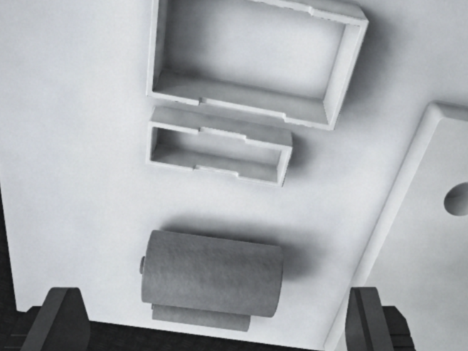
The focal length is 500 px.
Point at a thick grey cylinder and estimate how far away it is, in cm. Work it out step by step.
Pixel: (247, 289)
Edges: (140, 264), (281, 282)
Apparent span = √((281 − 140)² + (282 − 264)²) = 142 px
Actual span ≈ 6.0 cm
Distance from the camera = focal length × actual span ÷ apparent span = 500 × 6.0 ÷ 142 = 21.1 cm
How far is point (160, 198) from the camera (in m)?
0.220
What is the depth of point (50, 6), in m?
0.171
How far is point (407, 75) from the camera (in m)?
0.186
